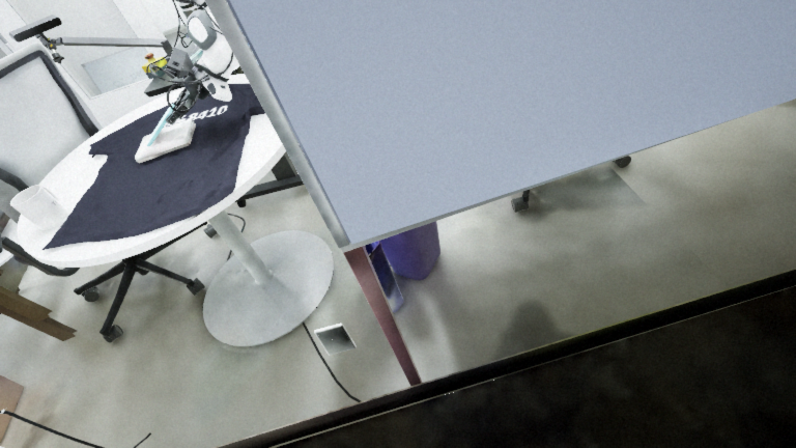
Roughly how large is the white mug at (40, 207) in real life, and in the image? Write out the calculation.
True size ≈ 12.7 cm
Edge pixels: (23, 190), (57, 224)
Size in pixels = √((57 - 23)² + (224 - 190)²) = 48 px
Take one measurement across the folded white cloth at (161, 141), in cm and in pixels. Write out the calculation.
True size ≈ 17.7 cm
Edge pixels: (138, 150), (194, 130)
Size in pixels = √((194 - 138)² + (150 - 130)²) = 59 px
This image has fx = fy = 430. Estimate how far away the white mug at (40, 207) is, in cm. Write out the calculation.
Distance from the camera = focal length · true size / size in pixels = 430 · 12.7 / 48 = 113.8 cm
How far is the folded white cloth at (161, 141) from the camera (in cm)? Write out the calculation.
Distance from the camera = focal length · true size / size in pixels = 430 · 17.7 / 59 = 129.0 cm
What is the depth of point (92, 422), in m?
1.60
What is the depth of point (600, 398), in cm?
122.0
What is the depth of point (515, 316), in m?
1.46
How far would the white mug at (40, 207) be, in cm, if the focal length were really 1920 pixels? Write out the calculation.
Distance from the camera = focal length · true size / size in pixels = 1920 · 12.7 / 48 = 508.0 cm
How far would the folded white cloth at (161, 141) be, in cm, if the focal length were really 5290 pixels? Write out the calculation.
Distance from the camera = focal length · true size / size in pixels = 5290 · 17.7 / 59 = 1587.0 cm
